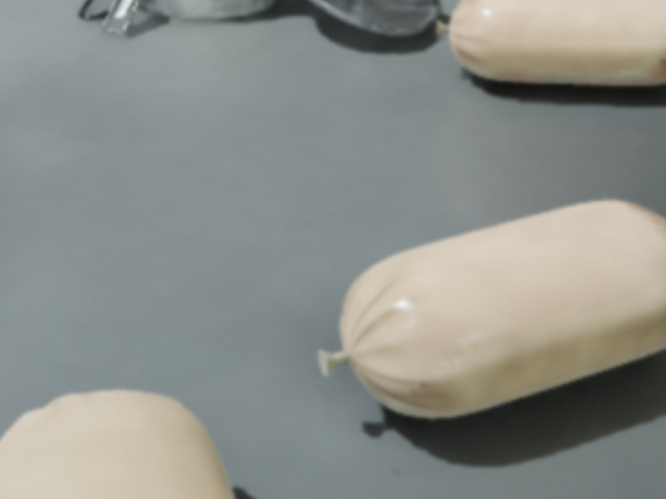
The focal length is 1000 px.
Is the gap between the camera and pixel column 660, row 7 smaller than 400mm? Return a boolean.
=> false
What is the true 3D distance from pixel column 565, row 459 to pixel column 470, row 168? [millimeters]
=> 268mm
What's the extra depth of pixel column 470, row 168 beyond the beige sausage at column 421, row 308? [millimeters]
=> 236mm
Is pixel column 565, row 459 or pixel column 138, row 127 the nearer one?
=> pixel column 565, row 459
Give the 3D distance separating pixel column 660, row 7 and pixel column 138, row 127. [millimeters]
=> 394mm
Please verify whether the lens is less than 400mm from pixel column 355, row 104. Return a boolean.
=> false
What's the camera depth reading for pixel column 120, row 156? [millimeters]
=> 718mm
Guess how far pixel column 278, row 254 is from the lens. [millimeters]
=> 613mm
